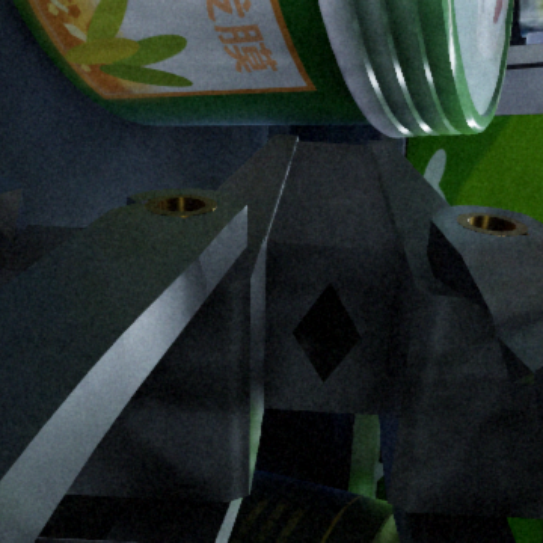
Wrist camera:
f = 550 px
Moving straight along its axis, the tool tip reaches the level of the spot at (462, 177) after 0.17 m.
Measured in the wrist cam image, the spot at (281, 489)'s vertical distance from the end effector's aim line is 0.11 m down.
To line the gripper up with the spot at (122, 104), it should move 0.05 m left and 0.01 m up.
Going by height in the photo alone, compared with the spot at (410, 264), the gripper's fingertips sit higher.
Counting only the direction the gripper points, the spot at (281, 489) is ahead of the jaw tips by 0.03 m.
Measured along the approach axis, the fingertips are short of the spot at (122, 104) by 0.03 m.
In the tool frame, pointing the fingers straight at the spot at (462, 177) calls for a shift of 0.07 m right and 0.04 m down.
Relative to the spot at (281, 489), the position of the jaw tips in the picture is higher.
